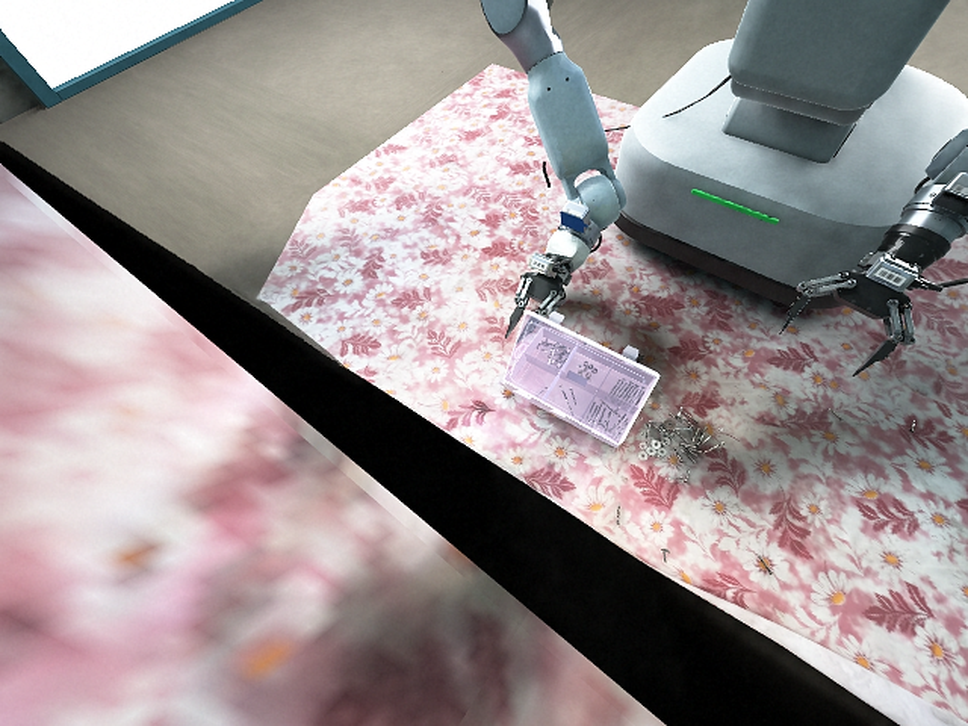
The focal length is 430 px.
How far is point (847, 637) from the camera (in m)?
0.618
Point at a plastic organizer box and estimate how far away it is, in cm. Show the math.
Pixel: (542, 357)
Opposite edges: (515, 343), (642, 406)
Size in the image = sqrt((642 - 515)^2 + (406 - 343)^2) = 142 px
Physical size: about 23.9 cm
Distance from the camera = focal length * physical size / size in the image = 430 * 23.9 / 142 = 72.4 cm
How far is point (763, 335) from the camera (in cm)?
89.0
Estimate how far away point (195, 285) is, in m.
1.085
